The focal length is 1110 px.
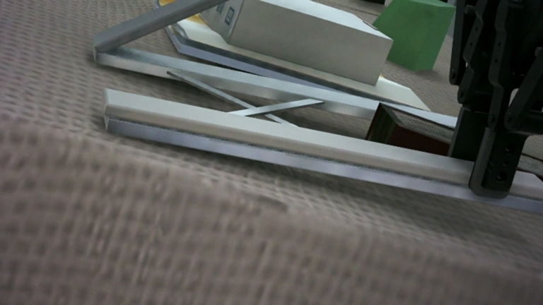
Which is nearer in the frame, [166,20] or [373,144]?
[373,144]

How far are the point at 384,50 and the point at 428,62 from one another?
0.894 ft

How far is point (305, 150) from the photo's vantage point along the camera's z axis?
22.90 inches

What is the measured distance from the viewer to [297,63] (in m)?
0.847

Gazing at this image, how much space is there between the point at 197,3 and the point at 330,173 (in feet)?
0.513

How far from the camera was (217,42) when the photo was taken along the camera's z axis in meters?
0.818

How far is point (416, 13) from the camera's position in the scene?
3.578 feet

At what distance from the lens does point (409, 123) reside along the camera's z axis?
0.682m

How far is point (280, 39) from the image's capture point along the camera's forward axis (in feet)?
2.740

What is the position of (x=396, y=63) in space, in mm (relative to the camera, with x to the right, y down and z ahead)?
(124, -89, 1103)

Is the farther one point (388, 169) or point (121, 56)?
point (121, 56)

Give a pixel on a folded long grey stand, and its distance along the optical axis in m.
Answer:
(395,160), 0.595 m

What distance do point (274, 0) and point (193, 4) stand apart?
0.598ft

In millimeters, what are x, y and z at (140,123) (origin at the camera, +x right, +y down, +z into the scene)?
(-66, -14, 559)

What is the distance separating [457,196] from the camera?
23.98 inches

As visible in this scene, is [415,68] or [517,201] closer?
[517,201]

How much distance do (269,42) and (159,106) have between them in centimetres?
27.4

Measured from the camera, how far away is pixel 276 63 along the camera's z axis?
2.703 ft
